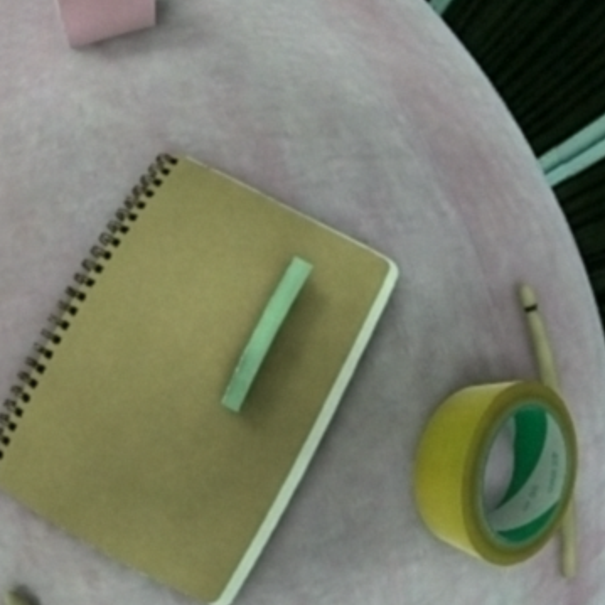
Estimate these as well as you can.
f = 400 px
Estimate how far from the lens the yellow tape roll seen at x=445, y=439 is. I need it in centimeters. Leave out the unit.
20.0
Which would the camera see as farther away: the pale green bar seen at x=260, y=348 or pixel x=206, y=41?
pixel x=206, y=41
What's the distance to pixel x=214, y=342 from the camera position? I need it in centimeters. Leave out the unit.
19.2
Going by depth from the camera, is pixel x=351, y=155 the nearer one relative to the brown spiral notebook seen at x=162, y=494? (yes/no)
No.
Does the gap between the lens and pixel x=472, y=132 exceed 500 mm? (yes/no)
No.
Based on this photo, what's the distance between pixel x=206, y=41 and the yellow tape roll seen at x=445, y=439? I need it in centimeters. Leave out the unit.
31.6
